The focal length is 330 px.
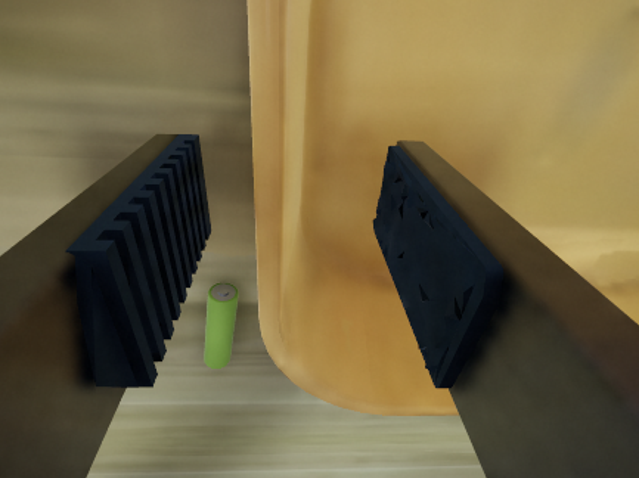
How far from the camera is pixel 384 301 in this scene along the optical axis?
0.149 metres

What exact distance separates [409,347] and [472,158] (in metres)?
0.079

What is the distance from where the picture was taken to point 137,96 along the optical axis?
0.108 m

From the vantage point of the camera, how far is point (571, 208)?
0.486 ft

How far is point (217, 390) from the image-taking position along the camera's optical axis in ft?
0.687

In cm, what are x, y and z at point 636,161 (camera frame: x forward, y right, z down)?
(13.7, 12.7, -3.2)

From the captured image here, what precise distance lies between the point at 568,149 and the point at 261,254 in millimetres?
130

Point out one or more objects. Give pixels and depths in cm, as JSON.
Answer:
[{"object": "light green battery", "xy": [216, 340], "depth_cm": 16.2}]

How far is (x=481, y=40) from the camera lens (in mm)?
106

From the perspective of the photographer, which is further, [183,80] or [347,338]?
[347,338]

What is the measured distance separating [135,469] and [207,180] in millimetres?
264

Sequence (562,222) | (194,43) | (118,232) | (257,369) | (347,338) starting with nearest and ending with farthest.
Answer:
(118,232)
(194,43)
(347,338)
(562,222)
(257,369)

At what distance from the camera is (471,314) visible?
1.55 inches

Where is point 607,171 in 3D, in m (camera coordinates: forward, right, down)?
(0.139, 0.117, -0.028)

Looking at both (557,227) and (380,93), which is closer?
(380,93)

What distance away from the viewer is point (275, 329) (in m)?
0.089

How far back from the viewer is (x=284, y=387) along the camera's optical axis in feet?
0.698

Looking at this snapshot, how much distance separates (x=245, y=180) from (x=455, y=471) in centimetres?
31.5
